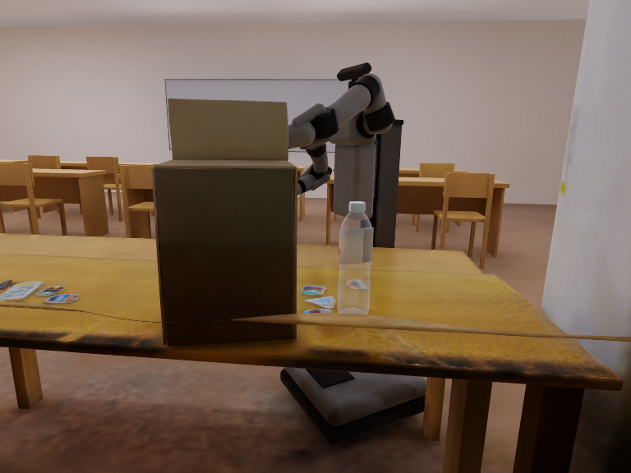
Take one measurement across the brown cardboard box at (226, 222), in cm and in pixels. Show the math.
True size ≈ 43.0 cm
Opposite edges: (220, 100), (233, 342)
Size in the image = √((233 - 220)² + (342 - 100)²) = 242 px
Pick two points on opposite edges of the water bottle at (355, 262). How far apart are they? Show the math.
True size ≈ 6.3 cm
Opposite edges: (338, 262), (371, 263)
Size in the image = √((371 - 338)² + (263 - 262)²) = 33 px
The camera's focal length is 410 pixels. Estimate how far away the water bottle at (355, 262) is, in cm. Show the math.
Distance from the camera = focal length · true size / size in the image = 410 · 6.3 / 33 = 78.3 cm
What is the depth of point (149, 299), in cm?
89.2
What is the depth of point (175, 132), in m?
0.738
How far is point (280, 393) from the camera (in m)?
1.891
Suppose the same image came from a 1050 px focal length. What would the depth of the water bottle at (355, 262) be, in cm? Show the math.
Distance from the camera = focal length · true size / size in the image = 1050 · 6.3 / 33 = 200.5 cm
